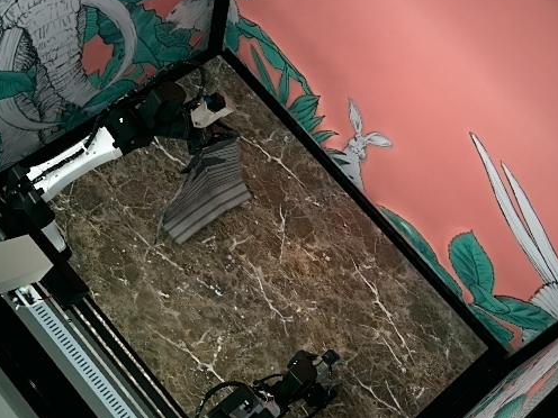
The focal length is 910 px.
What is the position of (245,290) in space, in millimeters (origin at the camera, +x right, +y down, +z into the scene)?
(-83, 206, 2292)

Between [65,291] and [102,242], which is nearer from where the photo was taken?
[65,291]

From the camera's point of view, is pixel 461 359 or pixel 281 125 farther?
pixel 281 125

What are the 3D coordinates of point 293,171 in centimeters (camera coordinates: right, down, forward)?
(3.8, -10.2, 245.6)

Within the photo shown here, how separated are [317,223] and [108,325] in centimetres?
59.9

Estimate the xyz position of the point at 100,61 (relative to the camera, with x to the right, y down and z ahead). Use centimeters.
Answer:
(-44.5, -37.0, 230.1)

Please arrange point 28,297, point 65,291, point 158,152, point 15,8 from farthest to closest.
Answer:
point 158,152 > point 28,297 > point 15,8 > point 65,291

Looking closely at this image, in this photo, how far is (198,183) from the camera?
224.5cm

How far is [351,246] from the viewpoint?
93.90 inches

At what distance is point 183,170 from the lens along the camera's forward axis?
2.072 metres

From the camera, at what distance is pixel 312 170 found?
8.091ft

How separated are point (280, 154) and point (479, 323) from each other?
27.54 inches

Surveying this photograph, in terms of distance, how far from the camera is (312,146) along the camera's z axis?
252.2 cm

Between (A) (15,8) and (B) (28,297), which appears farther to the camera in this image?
(B) (28,297)

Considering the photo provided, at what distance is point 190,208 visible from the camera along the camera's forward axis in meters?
2.352

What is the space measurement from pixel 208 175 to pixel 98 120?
47.0 cm

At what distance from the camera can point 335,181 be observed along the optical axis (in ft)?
8.076

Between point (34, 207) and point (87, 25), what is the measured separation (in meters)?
0.536

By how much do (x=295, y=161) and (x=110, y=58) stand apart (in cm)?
55.0

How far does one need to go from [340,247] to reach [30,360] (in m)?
1.456

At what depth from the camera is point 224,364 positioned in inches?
86.77

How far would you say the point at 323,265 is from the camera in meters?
2.351

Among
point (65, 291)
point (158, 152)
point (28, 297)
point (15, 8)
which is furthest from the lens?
point (158, 152)
